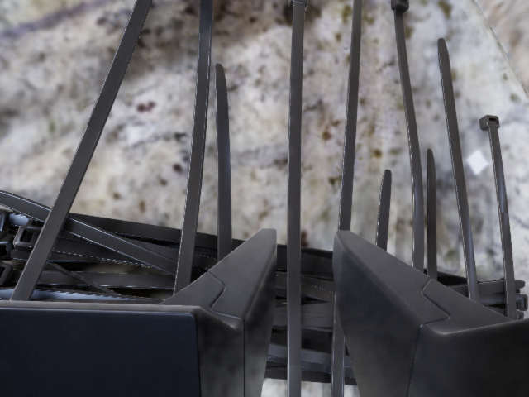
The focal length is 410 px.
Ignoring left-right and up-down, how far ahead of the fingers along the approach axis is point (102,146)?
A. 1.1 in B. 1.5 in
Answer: B.
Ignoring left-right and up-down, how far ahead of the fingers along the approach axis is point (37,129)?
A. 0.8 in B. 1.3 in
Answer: B.
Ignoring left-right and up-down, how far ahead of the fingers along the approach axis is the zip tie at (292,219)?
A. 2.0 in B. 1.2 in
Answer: B.
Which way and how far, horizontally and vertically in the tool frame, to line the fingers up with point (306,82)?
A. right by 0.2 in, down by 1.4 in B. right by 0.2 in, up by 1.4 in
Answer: B.
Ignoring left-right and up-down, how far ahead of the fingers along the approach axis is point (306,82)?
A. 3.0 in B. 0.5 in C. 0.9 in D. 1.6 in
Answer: A.
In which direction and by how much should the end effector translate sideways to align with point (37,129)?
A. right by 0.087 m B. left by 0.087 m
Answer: B.
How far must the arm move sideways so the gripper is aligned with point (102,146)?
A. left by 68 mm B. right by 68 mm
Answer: A.
